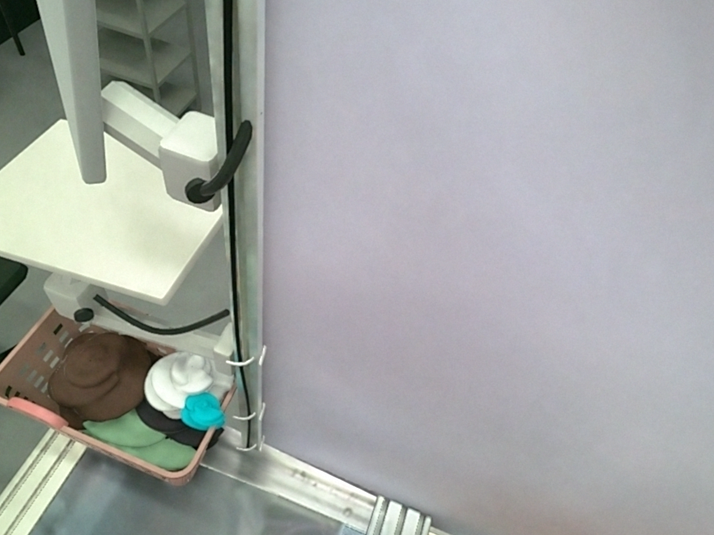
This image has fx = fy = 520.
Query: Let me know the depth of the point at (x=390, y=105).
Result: Roughly 11.5 in
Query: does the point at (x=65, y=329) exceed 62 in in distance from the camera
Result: Nope
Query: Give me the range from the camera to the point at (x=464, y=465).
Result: Roughly 25.1 in
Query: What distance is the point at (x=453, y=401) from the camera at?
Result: Roughly 20.6 in
